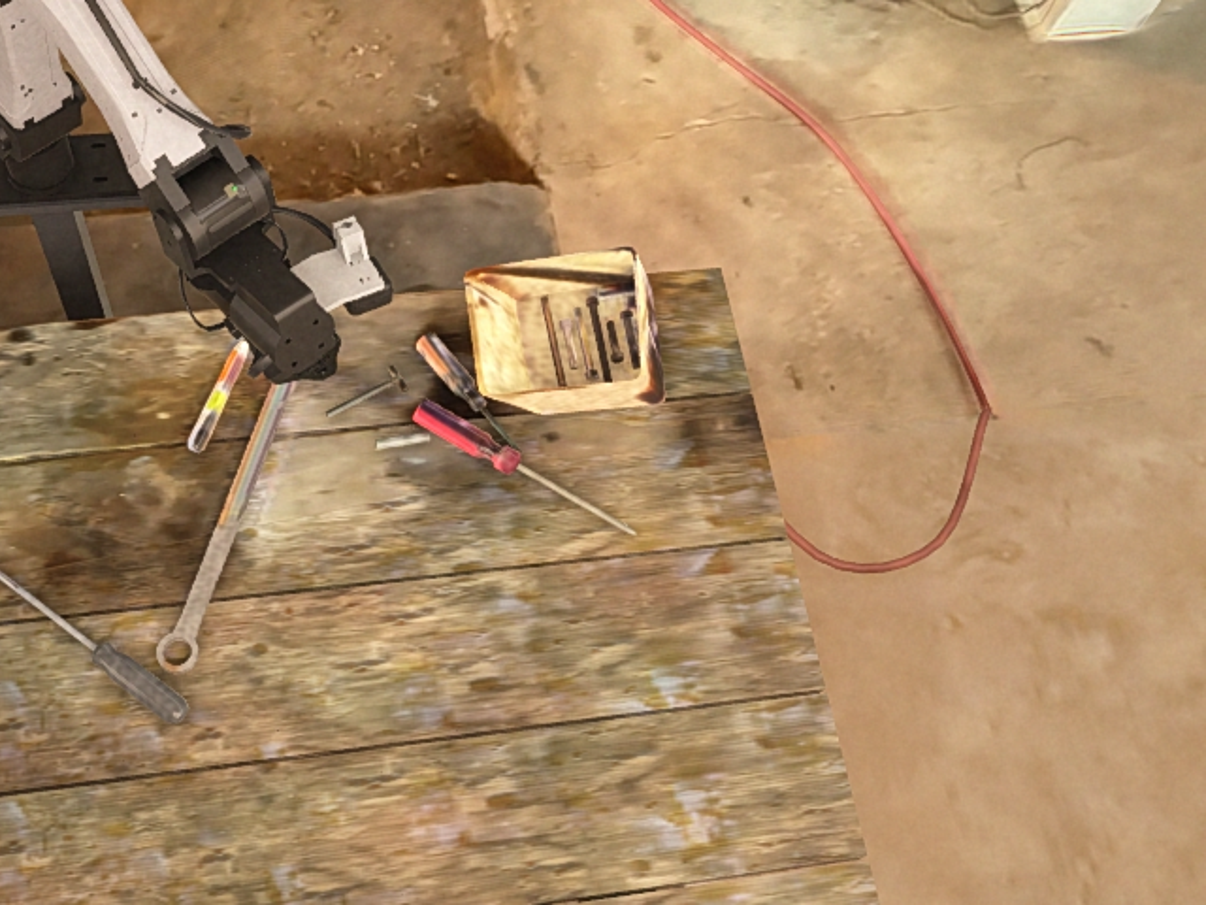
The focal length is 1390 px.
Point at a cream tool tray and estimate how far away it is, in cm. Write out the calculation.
Location: (603, 276)
Edge pixels: (554, 256), (574, 410)
Apparent size = √((574 - 554)² + (410 - 256)²) = 155 px
True size ≈ 14.8 cm
Distance = focal length · true size / apparent size = 1390 · 14.8 / 155 = 132.7 cm
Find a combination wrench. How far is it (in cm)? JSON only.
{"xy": [251, 453], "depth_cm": 126.5}
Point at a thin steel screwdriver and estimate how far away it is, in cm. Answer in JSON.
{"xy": [153, 687], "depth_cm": 115.3}
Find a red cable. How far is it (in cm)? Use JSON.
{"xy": [931, 298], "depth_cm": 236.3}
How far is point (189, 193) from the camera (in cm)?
100.0
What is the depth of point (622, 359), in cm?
133.8
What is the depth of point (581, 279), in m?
1.360
